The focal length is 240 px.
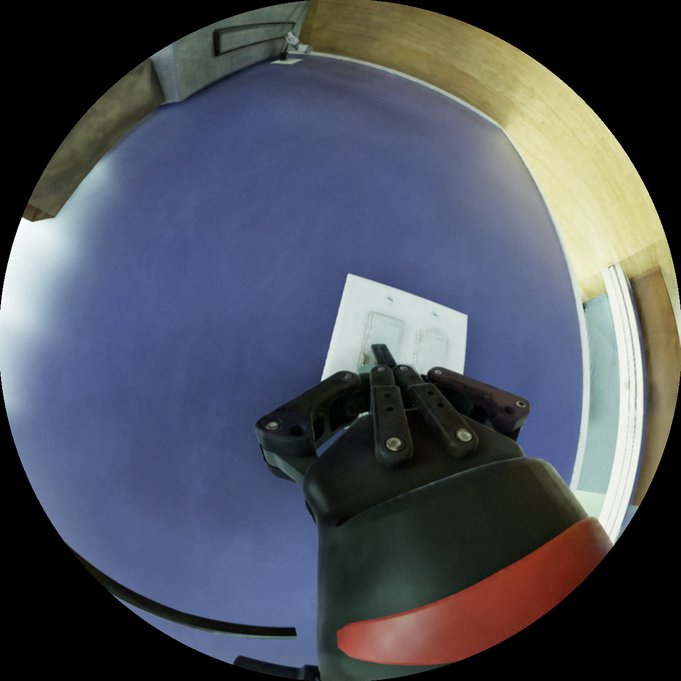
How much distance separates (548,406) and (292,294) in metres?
0.361

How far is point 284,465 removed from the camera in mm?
77

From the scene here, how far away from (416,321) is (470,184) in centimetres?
30.8

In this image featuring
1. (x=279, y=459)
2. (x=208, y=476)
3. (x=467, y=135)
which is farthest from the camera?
(x=467, y=135)

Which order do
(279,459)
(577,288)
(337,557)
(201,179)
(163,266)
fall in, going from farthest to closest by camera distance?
1. (577,288)
2. (201,179)
3. (163,266)
4. (279,459)
5. (337,557)

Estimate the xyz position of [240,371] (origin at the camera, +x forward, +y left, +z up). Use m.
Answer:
(0.165, 0.075, -0.023)

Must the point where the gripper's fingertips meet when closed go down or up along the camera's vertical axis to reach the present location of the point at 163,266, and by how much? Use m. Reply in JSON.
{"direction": "up", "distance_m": 0.079}

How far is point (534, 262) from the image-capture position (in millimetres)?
293

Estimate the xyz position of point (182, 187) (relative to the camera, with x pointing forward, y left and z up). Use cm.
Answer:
(18.8, 18.2, 17.7)

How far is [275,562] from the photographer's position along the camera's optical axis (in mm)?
131

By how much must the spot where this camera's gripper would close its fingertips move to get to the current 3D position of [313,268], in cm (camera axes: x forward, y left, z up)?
(2.7, 5.0, 7.4)

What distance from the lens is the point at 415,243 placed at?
22.8 cm

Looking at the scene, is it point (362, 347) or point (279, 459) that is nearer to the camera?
point (279, 459)

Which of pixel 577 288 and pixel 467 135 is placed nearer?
pixel 577 288

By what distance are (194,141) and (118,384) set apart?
0.336 metres

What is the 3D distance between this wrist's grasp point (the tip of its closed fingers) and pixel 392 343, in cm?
2.5

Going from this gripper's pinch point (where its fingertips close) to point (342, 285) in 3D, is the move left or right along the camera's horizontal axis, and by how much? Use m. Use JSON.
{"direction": "left", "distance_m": 0.025}

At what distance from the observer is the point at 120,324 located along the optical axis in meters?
0.147

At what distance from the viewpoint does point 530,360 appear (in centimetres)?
23.7

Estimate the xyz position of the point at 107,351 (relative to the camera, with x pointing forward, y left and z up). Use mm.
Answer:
(138, 210, -10)

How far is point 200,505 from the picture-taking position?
0.432 ft

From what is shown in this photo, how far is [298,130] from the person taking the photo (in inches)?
9.62

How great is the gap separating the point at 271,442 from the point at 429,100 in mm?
912

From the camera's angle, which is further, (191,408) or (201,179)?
(201,179)

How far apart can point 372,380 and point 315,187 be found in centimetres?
21.9

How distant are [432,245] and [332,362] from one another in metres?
0.174

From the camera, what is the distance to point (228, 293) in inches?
6.90
